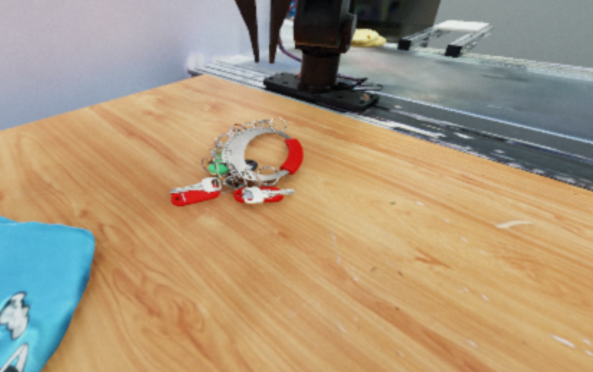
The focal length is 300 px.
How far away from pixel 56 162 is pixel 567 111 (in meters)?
0.726

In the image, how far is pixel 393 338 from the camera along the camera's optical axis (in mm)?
207

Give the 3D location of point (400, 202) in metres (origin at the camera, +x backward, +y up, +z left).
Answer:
(-0.315, -0.013, -0.092)

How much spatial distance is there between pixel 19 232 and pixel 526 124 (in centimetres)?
61.1

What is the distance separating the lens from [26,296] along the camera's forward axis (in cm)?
16.4

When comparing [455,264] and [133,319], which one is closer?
[133,319]

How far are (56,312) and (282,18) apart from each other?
0.259 m

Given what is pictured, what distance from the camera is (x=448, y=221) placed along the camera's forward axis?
302mm

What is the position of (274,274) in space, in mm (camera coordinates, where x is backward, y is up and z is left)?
(-228, -63, 21)

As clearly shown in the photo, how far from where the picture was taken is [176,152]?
0.344m

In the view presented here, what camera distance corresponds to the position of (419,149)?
1.336 feet

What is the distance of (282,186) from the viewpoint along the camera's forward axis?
313 mm

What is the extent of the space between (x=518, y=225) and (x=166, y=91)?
20.37 inches

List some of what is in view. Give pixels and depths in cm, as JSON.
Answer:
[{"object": "keyring", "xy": [233, 153], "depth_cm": 33.5}]

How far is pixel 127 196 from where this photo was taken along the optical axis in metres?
0.270

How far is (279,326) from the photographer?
0.198 meters

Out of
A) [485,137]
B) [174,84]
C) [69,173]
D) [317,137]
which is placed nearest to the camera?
[69,173]

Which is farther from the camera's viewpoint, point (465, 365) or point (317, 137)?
point (317, 137)
